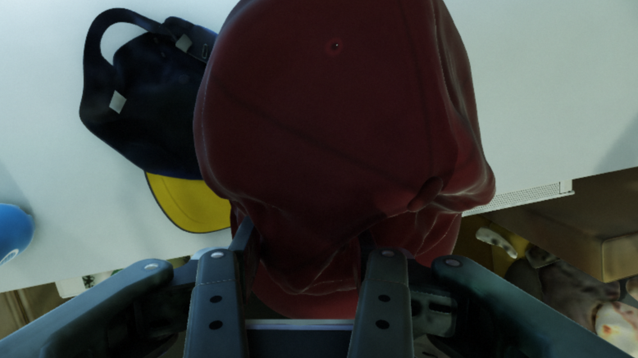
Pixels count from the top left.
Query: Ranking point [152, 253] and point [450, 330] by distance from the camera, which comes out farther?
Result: point [152, 253]
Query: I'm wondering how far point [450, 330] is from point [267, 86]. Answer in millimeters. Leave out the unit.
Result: 96
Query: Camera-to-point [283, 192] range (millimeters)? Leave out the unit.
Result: 105
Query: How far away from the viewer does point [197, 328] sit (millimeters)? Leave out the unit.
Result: 67
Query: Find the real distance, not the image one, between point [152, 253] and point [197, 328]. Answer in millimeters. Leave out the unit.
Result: 436
